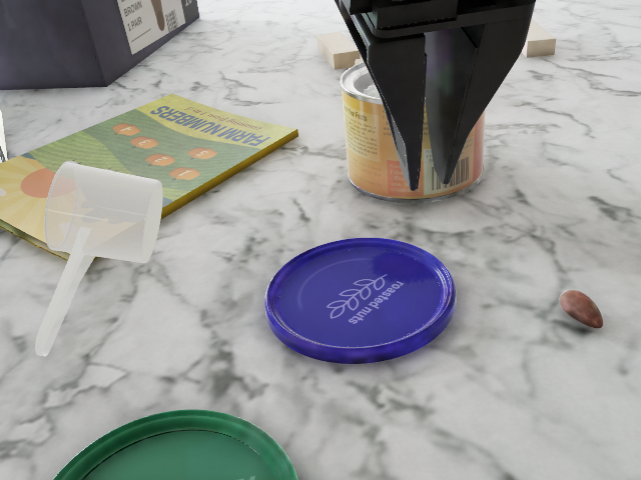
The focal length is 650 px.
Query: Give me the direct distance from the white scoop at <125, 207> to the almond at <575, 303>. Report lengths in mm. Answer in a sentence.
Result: Taking depth into account, the white scoop at <125, 207> and the almond at <575, 303> are 211 millimeters apart.
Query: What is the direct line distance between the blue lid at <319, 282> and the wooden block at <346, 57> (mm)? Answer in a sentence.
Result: The blue lid at <319, 282> and the wooden block at <346, 57> sit about 338 millimeters from each other.
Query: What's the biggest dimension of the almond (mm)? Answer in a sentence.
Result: Taking its longest dimension, the almond measures about 22 millimeters.
